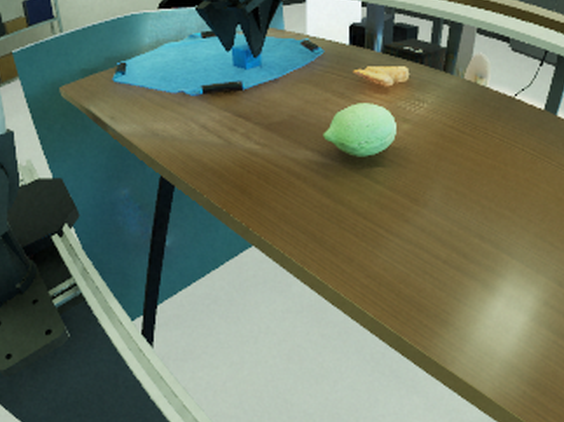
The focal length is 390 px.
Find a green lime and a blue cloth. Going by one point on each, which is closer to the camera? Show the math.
Green lime: pixel (376, 129), depth ≈ 29.5 cm
Blue cloth: pixel (178, 61), depth ≈ 55.6 cm
Compare the depths: 29.5 < 55.6
Closer to the camera: green lime
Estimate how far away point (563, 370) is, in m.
0.162
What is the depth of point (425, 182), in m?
0.295
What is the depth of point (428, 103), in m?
0.418
